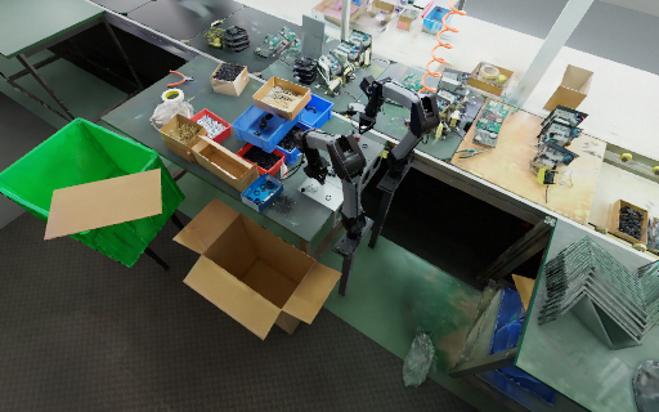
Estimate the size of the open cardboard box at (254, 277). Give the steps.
Physical size ≈ 76.4 cm
Edge pixels: (178, 232), (316, 315)
Size in the image = √((316 − 178)² + (315 − 232)²) = 161 px
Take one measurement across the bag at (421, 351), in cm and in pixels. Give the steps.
Physical size ≈ 31.4 cm
Edge pixels: (409, 386), (428, 331)
Size in the image = √((428 − 409)² + (386 − 331)²) = 58 px
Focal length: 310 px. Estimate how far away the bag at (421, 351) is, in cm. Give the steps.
Depth = focal length × physical size / size in the image = 310 × 31.4 / 58 = 167.8 cm
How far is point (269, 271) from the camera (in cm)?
200.4
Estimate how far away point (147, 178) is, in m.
1.401
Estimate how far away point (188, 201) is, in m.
2.282
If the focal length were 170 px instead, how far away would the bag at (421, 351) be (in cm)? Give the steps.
Depth = focal length × physical size / size in the image = 170 × 31.4 / 58 = 92.0 cm
